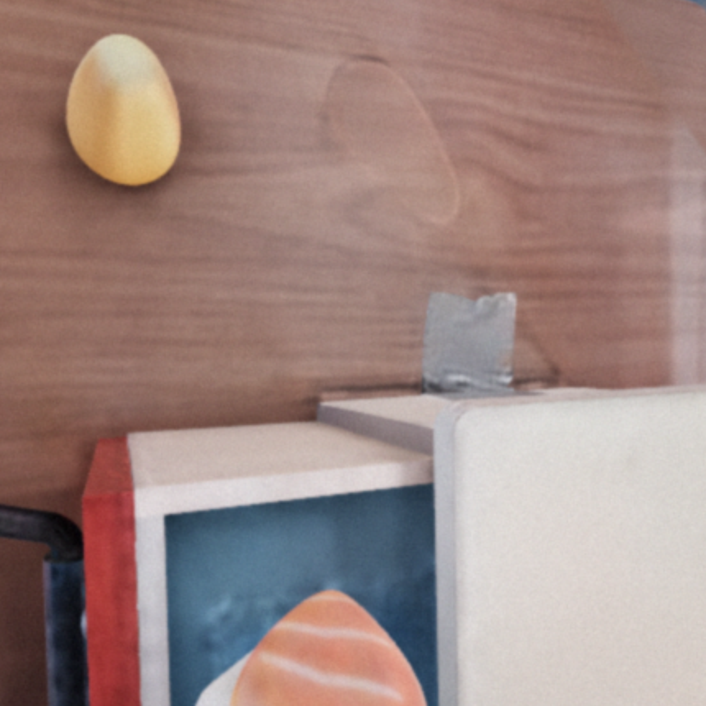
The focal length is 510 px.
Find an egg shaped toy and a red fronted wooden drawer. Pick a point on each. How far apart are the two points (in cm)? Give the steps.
Egg shaped toy: at (132, 104), depth ≈ 13.6 cm
Red fronted wooden drawer: at (96, 583), depth ≈ 9.5 cm
Offset in the image plane ≈ 11.2 cm
Depth offset = 13.6 − 9.5 = 4.1 cm
Total distance = √(offset in the image plane² + depth offset²) = √(11.2² + 4.1²) = 11.9 cm
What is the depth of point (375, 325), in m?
0.21
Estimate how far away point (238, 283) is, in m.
0.19
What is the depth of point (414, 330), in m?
0.21
